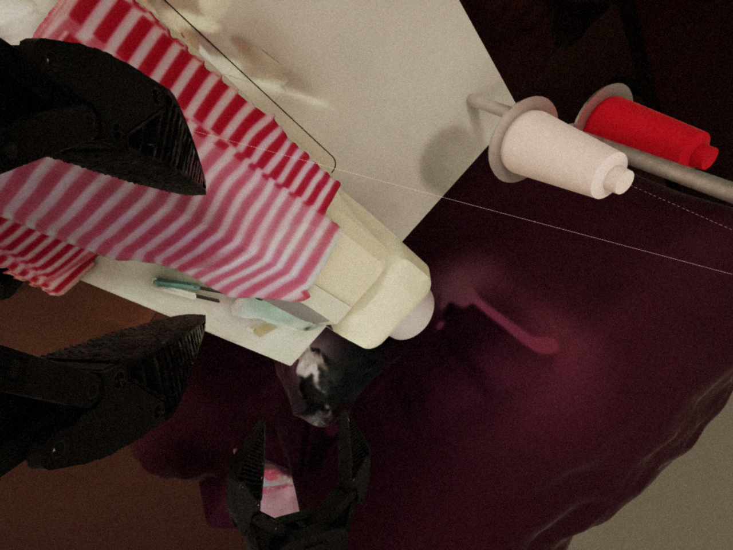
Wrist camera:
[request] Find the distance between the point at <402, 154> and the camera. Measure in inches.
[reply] ~24.7 inches
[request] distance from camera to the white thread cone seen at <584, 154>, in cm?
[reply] ~39.6 centimeters
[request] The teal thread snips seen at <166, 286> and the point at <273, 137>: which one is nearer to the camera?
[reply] the point at <273, 137>
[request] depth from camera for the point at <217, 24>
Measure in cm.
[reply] ~44.8 centimeters
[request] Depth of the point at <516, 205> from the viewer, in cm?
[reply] ~105.1 centimeters
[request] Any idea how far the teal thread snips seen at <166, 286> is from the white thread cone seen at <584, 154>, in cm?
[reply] ~49.9 centimeters
